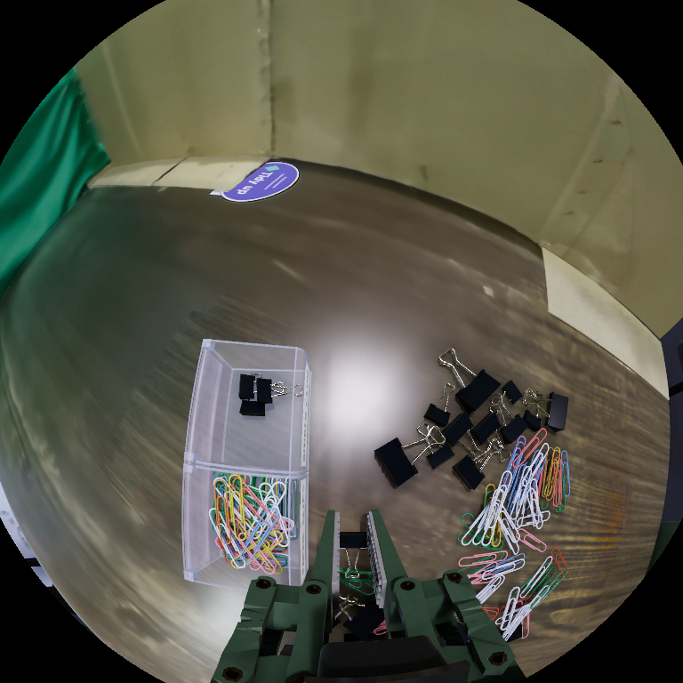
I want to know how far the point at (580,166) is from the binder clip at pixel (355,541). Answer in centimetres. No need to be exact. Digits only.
46
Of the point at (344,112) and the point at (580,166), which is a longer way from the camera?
point at (344,112)
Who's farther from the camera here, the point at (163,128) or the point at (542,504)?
point at (163,128)
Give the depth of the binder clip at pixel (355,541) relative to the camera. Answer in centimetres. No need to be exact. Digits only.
14
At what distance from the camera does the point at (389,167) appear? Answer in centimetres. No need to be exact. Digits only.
34
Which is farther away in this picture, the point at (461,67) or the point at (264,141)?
point at (264,141)
